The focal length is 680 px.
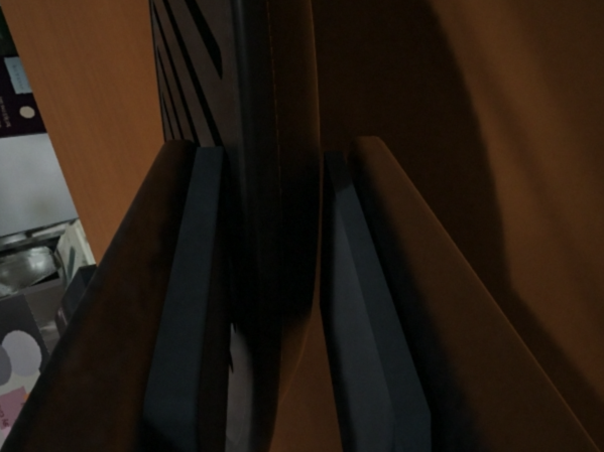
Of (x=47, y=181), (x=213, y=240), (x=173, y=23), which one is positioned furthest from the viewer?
(x=47, y=181)

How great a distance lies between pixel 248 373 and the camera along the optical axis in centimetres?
6.9

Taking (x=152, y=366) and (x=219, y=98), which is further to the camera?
(x=219, y=98)

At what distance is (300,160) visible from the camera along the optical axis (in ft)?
0.211

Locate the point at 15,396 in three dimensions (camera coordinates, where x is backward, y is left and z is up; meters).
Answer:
(-1.092, 0.473, -0.282)

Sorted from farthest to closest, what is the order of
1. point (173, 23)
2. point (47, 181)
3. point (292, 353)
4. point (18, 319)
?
point (47, 181)
point (18, 319)
point (173, 23)
point (292, 353)

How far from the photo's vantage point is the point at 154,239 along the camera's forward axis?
0.052 m

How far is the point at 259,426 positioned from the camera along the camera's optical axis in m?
0.072

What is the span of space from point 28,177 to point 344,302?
1.417 m

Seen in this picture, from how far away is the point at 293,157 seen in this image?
2.48 inches

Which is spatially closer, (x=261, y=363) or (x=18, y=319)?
(x=261, y=363)

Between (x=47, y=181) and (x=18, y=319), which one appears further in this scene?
(x=47, y=181)

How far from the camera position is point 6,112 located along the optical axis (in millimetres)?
1394

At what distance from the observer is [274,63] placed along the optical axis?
0.192 feet

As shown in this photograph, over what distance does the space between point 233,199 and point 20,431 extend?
37mm

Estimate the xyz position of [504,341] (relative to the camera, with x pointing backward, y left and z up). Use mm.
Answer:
(-41, -12, -7)

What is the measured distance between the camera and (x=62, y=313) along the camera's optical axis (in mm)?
1359

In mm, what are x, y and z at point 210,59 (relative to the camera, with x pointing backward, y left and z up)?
(-71, 10, 18)

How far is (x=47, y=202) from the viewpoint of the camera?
53.46 inches

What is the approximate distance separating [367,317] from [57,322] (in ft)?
4.877

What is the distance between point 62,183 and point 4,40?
0.362 m
